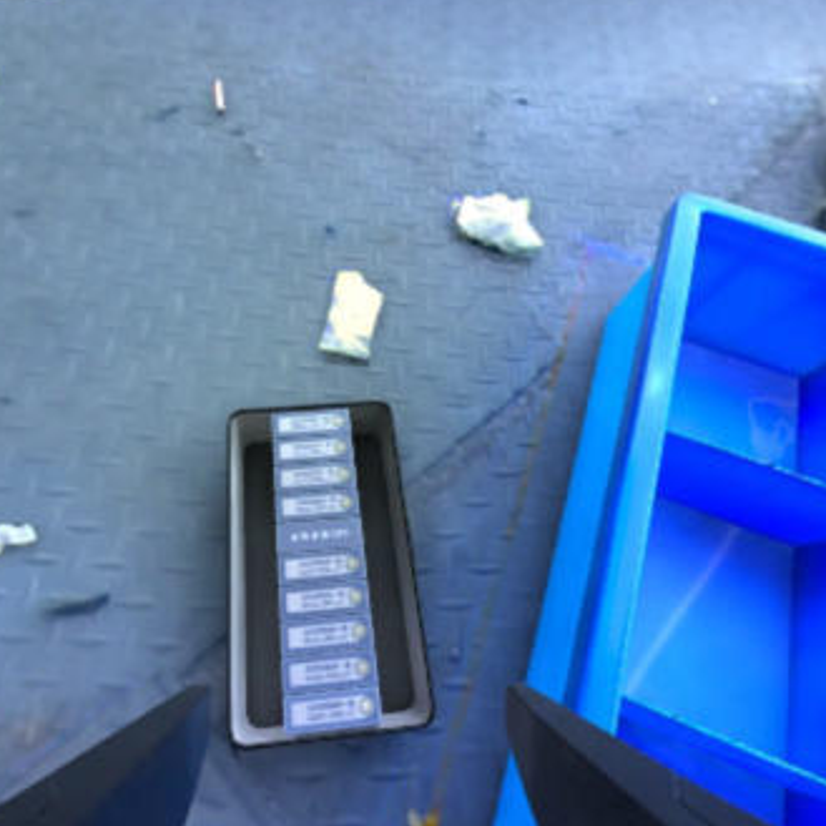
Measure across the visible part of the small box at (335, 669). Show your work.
True span ≈ 4.5 cm
Edges: (281, 676), (376, 665)
Span in pixels = √((376 − 281)² + (676 − 665)²) = 96 px
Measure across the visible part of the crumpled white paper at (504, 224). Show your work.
True span ≈ 6.0 cm
Edges: (456, 224), (531, 224)
Span in pixels = 531 − 456 = 75 px
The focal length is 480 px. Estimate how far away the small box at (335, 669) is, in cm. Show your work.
Depth = focal length × true span ÷ span in pixels = 480 × 4.5 ÷ 96 = 22.5 cm
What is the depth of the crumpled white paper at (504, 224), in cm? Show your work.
Depth = focal length × true span ÷ span in pixels = 480 × 6.0 ÷ 75 = 38.4 cm
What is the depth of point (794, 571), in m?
0.300
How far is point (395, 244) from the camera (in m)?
0.400
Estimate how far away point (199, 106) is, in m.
0.456
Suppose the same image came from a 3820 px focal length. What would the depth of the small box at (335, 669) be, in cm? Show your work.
Depth = focal length × true span ÷ span in pixels = 3820 × 4.5 ÷ 96 = 179.1 cm
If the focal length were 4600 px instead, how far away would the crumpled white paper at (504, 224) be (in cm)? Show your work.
Depth = focal length × true span ÷ span in pixels = 4600 × 6.0 ÷ 75 = 368.0 cm
